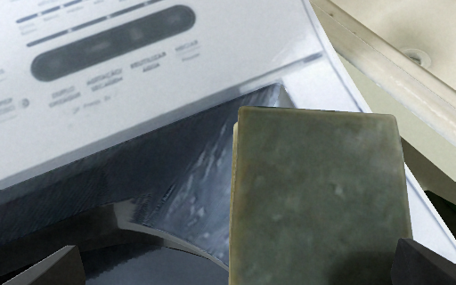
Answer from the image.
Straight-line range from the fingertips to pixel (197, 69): 14 cm.
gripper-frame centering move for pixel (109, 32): Left: 8 cm; up: 3 cm.
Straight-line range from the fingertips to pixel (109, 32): 17 cm.
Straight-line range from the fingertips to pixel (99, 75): 15 cm.
